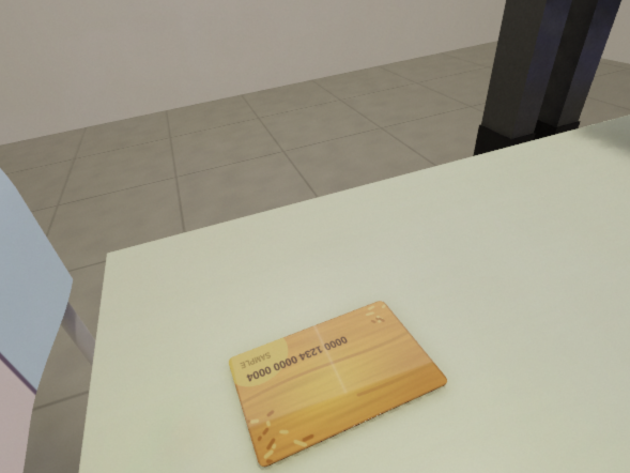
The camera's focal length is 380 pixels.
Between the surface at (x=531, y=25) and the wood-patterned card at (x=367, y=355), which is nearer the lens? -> the wood-patterned card at (x=367, y=355)
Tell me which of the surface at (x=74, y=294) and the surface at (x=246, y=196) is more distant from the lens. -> the surface at (x=246, y=196)
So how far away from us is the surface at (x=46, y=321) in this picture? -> 0.349 m
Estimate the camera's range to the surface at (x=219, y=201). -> 1.748 m
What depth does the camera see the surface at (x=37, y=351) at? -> 0.326 m
